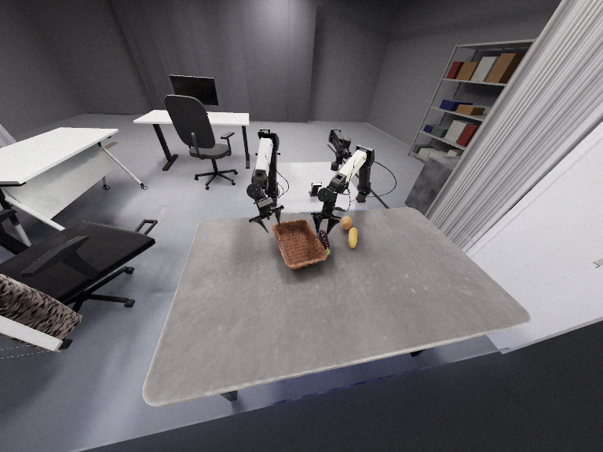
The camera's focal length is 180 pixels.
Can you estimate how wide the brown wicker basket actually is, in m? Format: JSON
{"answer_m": 0.195}
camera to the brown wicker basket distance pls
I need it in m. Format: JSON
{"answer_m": 0.883}
